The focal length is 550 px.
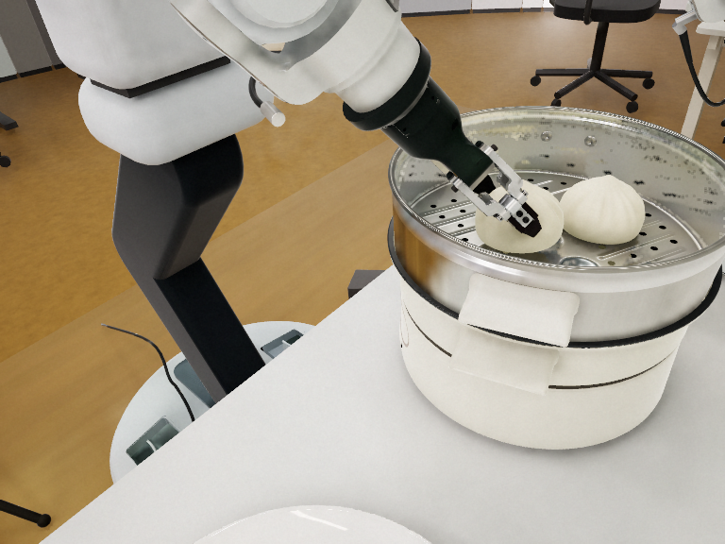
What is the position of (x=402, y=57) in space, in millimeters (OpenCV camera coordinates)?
(25, -136, 347)

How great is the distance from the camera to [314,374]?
0.61m

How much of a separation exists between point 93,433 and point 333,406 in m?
1.18

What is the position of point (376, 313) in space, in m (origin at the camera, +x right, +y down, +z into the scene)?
(0.017, 0.051, 0.678)

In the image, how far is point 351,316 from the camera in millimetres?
676

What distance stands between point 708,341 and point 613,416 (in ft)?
0.68

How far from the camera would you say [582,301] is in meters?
0.39

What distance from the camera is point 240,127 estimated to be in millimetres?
794

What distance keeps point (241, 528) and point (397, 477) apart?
0.14 metres

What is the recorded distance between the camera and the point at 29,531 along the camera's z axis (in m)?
1.27

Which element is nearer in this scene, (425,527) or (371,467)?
(425,527)

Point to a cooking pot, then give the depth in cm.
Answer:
(503, 358), 42.5 cm

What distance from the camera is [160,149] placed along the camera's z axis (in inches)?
27.81

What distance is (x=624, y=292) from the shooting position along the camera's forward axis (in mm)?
381

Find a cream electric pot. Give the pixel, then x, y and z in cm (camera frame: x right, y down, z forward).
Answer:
(472, 407), at (10.2, 12.5, 50.5)

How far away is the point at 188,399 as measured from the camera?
1.31 m

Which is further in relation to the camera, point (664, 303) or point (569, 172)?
point (569, 172)

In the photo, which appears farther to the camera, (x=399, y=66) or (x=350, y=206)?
(x=350, y=206)

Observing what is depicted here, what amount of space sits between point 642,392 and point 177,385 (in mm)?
1084
